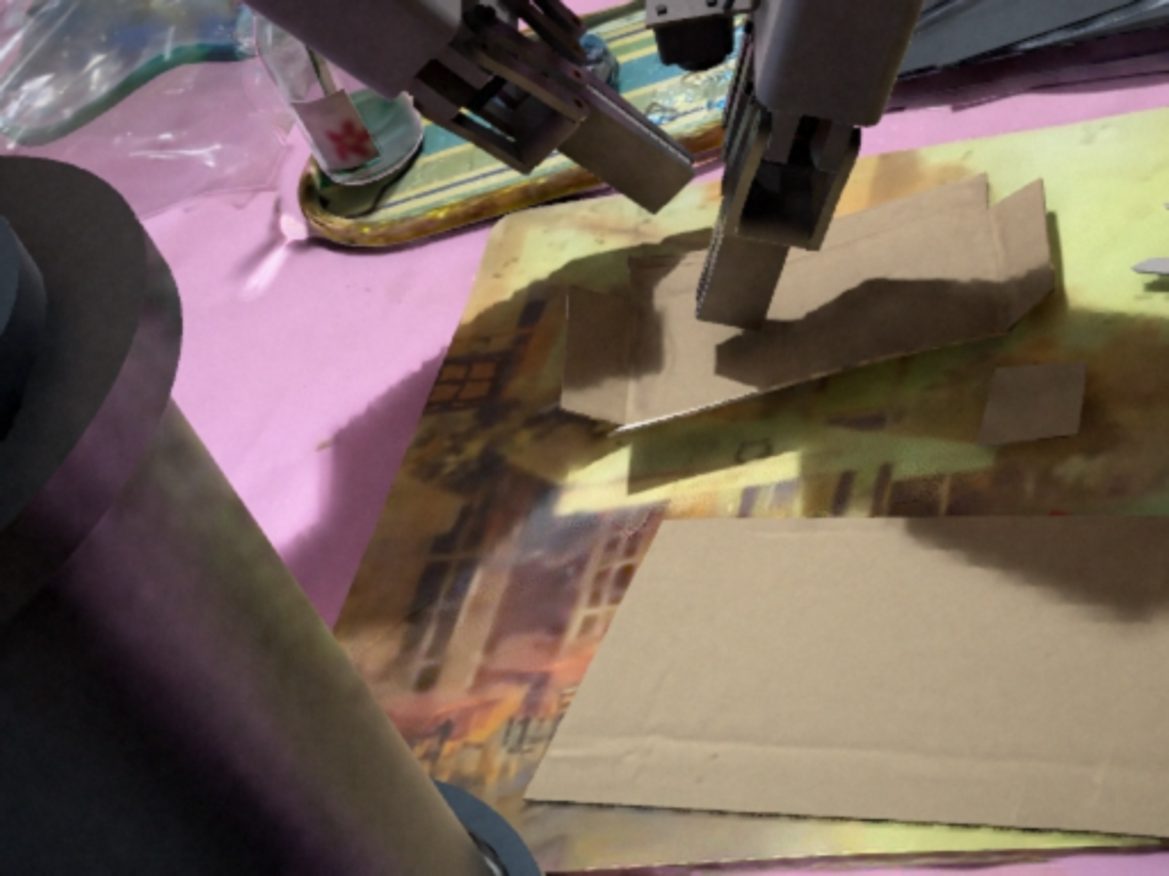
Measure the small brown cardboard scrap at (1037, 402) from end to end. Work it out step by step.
True size ≈ 3.2 cm
Opposite edges: (986, 407), (1082, 399)
Size in pixels = sqrt((1082 - 986)^2 + (407 - 399)^2) = 96 px
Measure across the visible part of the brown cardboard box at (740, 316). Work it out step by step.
True size ≈ 17.4 cm
Opposite edges: (564, 362), (1047, 236)
Size in pixels = sqrt((1047 - 564)^2 + (362 - 236)^2) = 499 px
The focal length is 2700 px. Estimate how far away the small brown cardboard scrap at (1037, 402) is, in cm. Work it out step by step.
Distance = focal length * true size / size in pixels = 2700 * 3.2 / 96 = 90.0 cm
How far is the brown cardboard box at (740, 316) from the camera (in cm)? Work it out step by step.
Distance = focal length * true size / size in pixels = 2700 * 17.4 / 499 = 94.1 cm
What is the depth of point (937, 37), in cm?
102.2
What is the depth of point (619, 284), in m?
1.009
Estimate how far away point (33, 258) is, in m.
0.526
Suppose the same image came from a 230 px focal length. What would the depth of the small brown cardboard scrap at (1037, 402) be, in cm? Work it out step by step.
Distance = focal length * true size / size in pixels = 230 * 3.2 / 96 = 7.7 cm
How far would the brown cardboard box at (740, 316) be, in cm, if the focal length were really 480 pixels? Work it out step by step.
Distance = focal length * true size / size in pixels = 480 * 17.4 / 499 = 16.7 cm
